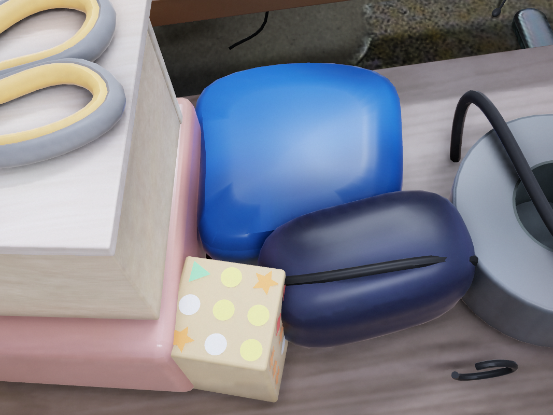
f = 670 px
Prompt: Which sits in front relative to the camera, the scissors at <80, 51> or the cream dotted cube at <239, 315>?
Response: the scissors

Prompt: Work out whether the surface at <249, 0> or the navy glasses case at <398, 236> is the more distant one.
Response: the surface at <249, 0>

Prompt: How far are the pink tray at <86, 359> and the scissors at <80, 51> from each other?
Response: 15.6 centimetres

